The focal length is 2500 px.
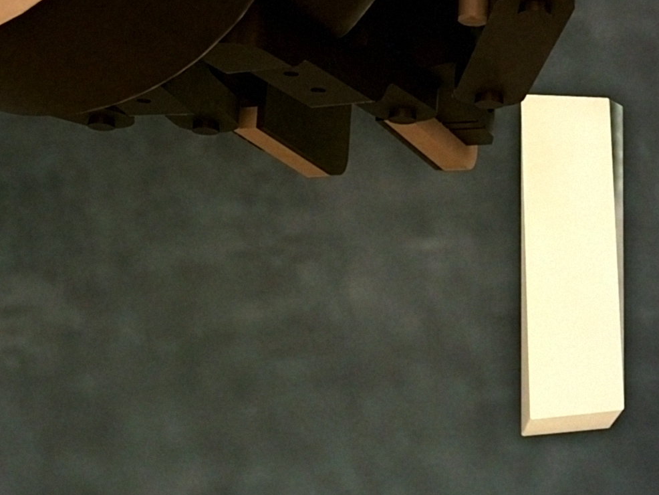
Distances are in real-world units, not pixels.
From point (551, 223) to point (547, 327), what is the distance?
2.5 centimetres

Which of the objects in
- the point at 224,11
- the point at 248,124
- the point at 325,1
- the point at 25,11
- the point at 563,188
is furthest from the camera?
the point at 563,188

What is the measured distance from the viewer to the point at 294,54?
38.9 cm

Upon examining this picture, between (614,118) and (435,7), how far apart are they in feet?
0.494

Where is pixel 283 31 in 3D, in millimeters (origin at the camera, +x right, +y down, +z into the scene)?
(-7, -33, 386)

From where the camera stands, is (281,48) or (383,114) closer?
(281,48)

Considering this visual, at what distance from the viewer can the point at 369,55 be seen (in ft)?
1.349

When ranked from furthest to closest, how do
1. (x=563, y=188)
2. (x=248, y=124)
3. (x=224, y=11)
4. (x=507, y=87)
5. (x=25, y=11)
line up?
1. (x=563, y=188)
2. (x=248, y=124)
3. (x=507, y=87)
4. (x=224, y=11)
5. (x=25, y=11)

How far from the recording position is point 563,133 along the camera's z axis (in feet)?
1.856

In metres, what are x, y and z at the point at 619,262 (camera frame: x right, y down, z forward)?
(0.065, 0.003, 0.556)

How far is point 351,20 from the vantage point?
393 mm

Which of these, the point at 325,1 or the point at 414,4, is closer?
the point at 325,1

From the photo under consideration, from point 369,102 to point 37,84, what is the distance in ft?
0.320

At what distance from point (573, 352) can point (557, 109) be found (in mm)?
58

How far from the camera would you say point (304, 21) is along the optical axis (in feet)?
1.287

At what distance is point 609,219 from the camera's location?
21.96 inches

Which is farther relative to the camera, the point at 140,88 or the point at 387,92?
the point at 387,92

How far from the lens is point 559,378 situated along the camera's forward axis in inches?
21.48

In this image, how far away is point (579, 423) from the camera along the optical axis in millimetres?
546

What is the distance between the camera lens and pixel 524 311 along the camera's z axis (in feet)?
1.819

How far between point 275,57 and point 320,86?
0.023 meters

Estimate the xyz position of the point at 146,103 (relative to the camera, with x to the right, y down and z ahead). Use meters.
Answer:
(-0.031, -0.024, 0.421)
